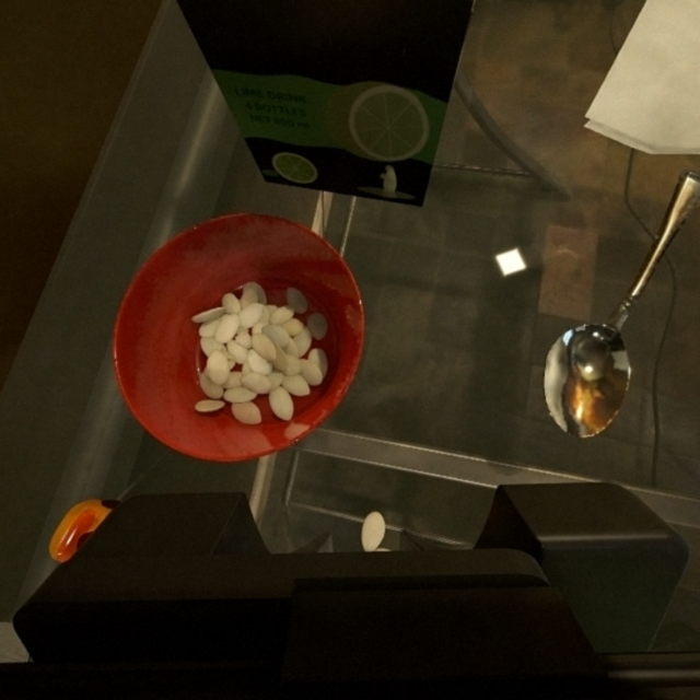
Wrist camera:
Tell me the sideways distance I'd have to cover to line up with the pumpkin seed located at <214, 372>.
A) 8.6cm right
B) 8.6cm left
B)
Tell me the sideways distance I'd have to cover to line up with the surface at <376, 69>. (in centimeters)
0.3cm right
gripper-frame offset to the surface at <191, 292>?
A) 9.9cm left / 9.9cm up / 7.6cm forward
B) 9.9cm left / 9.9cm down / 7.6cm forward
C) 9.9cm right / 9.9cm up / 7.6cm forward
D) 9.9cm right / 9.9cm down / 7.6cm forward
A)
